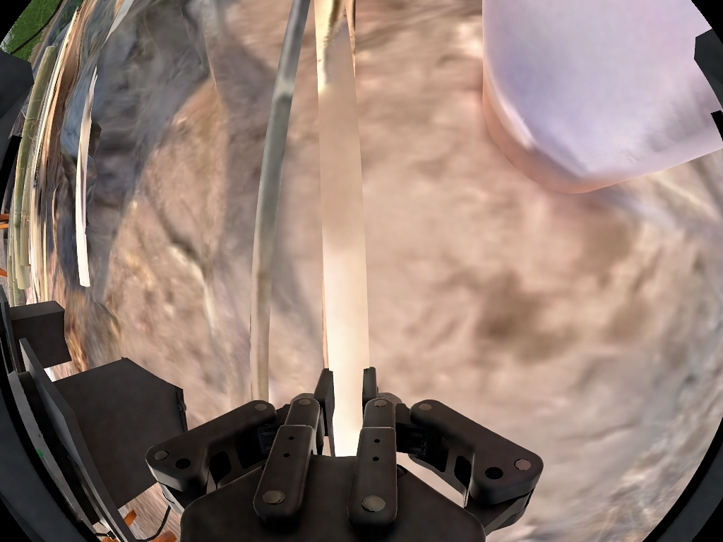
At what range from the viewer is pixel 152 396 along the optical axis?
0.28 m

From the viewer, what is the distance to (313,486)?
0.228 feet

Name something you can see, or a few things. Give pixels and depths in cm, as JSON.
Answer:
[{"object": "loose split bamboo strip", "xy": [337, 161], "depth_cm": 14.9}, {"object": "pale strip", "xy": [81, 171], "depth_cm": 29.9}, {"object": "green bamboo pole", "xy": [29, 284], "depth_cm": 68.7}]

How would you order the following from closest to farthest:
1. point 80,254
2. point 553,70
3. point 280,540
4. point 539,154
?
point 280,540 → point 553,70 → point 539,154 → point 80,254

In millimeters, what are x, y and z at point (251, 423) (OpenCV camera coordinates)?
(-43, 60, 100)

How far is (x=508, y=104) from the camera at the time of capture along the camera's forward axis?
0.395ft

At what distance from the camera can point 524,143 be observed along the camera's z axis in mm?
138

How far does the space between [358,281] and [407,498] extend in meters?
0.10

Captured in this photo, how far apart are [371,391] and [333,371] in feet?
0.10

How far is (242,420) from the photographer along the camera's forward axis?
99 mm

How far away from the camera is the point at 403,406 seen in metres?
0.12

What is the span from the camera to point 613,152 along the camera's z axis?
0.270 feet

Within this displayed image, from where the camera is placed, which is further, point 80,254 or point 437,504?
point 80,254

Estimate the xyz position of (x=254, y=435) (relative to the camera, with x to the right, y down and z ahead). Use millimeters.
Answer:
(-45, 69, 105)

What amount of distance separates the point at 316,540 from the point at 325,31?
24.3 cm

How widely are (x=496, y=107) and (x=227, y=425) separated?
20.7 cm

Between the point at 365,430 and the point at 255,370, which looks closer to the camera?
the point at 365,430

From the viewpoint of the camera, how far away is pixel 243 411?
0.343ft
